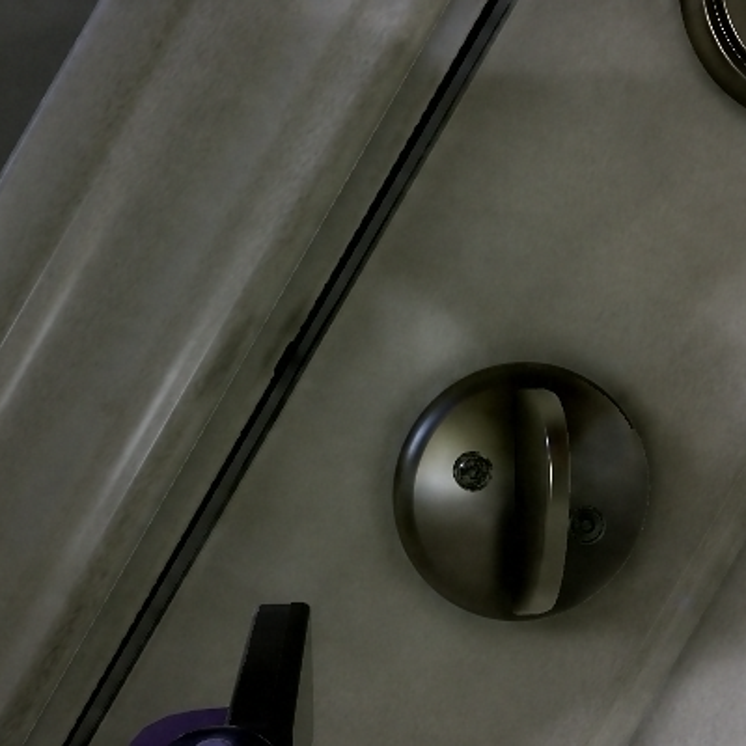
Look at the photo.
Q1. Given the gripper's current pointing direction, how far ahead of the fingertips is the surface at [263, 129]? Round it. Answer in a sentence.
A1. To be level with the surface at [263, 129], the gripper must still advance 3 inches.

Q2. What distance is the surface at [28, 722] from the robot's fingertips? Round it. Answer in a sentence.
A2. The gap from the gripper tips to the surface at [28, 722] is around 5 inches.

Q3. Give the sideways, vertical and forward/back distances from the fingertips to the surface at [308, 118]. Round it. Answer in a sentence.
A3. The end effector reaches the surface at [308, 118] with its fingertips after moving 2 inches to the left, 3 inches up and 3 inches forward.

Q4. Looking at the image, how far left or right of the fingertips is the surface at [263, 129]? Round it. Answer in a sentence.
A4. With respect to the gripper tips, the lateral displacement of the surface at [263, 129] is 2 inches to the left.

